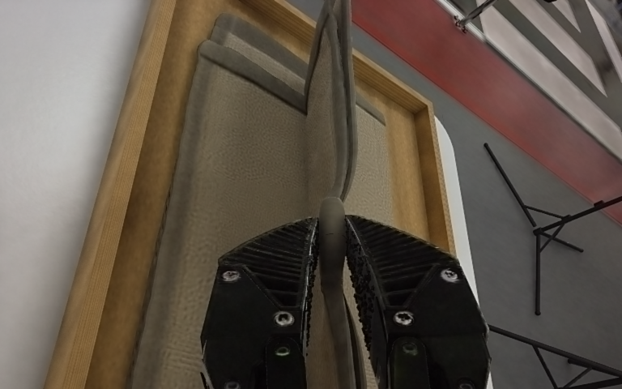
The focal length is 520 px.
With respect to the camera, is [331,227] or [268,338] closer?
[268,338]

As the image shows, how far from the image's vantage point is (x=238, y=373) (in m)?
0.11

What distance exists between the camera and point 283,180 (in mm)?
321

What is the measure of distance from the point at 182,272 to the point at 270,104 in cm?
13.8

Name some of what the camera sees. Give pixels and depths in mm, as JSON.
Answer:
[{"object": "wooden tray wall", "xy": [435, 217], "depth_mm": 417}]

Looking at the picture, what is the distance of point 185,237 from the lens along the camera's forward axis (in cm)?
25.6

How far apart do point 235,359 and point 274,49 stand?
293mm

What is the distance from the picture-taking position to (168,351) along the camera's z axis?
0.23 meters

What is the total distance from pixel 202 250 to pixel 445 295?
15.0cm

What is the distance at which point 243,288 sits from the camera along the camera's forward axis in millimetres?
141

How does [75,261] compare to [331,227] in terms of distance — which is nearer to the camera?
[331,227]

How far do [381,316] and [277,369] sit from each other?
0.03 m

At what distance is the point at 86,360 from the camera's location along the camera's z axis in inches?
7.64

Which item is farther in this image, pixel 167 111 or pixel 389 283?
pixel 167 111

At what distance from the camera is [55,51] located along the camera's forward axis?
271 millimetres

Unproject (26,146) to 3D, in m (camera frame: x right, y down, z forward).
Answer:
(-0.132, -0.022, 0.240)

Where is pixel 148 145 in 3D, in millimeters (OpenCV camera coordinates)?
(-86, -26, 275)

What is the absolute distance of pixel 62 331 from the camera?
21.1 centimetres
